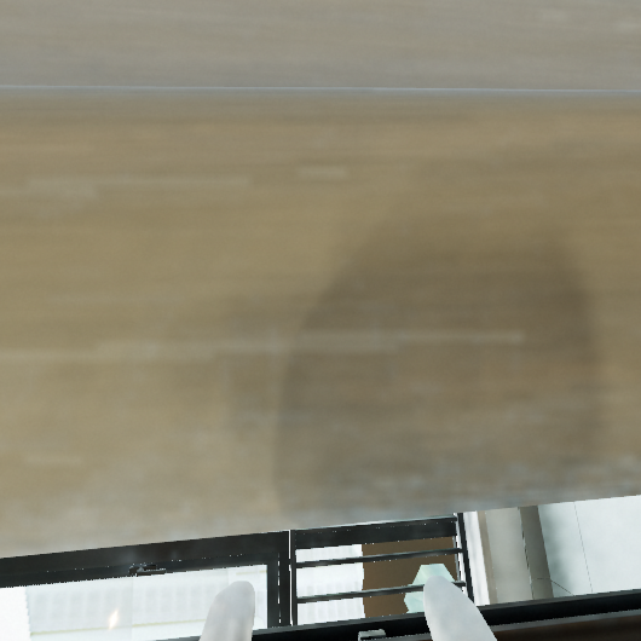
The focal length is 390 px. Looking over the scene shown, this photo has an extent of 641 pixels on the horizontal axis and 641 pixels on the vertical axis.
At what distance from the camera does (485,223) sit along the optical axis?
0.227 feet

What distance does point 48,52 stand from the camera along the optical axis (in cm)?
12.6

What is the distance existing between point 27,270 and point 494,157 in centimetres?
8.4

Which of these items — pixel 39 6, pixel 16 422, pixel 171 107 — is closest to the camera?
pixel 16 422

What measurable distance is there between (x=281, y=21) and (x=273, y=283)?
12.8 centimetres

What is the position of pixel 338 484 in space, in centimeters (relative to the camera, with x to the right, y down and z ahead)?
(0.3, 2.5, 6.6)

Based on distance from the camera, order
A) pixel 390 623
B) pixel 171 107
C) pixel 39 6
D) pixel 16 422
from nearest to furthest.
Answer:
pixel 16 422 < pixel 171 107 < pixel 39 6 < pixel 390 623

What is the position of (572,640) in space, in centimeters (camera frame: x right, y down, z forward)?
(19.1, 23.9, 33.7)

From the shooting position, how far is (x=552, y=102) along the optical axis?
8.9 cm

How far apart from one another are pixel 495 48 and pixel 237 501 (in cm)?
18.0

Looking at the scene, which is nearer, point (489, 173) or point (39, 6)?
point (489, 173)

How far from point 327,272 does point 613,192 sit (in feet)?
0.19

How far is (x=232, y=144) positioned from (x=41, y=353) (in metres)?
0.05

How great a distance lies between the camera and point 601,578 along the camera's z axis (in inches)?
62.04

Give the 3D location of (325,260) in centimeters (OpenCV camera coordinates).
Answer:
(0.1, -1.0, 6.4)

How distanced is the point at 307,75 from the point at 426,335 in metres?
0.12

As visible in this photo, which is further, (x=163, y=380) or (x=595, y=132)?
(x=595, y=132)

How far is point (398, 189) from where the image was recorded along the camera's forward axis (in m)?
0.07

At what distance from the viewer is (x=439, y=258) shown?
0.07 meters

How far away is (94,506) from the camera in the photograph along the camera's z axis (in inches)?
2.41

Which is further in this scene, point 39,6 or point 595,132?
point 39,6

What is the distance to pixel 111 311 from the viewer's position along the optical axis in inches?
2.32

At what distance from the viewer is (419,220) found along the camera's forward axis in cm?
6.8
